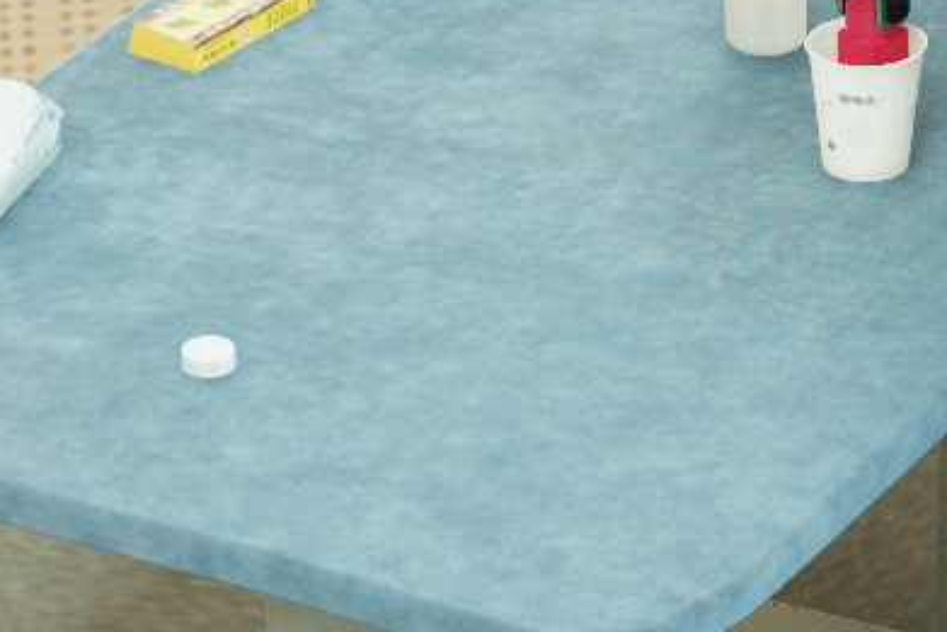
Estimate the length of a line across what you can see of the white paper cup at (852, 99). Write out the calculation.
Physical span ≈ 6.3 cm
Edges: (813, 96), (915, 104)
Span in pixels = √((915 - 813)² + (104 - 96)²) = 102 px
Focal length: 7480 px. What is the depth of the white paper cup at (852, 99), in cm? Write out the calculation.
Distance from the camera = focal length · physical span / span in pixels = 7480 · 6.3 / 102 = 462.0 cm
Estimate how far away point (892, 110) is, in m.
4.634
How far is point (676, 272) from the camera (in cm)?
457.2
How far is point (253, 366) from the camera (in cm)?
449.7
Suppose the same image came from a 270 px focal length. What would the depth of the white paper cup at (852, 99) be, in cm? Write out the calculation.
Distance from the camera = focal length · physical span / span in pixels = 270 · 6.3 / 102 = 16.7 cm
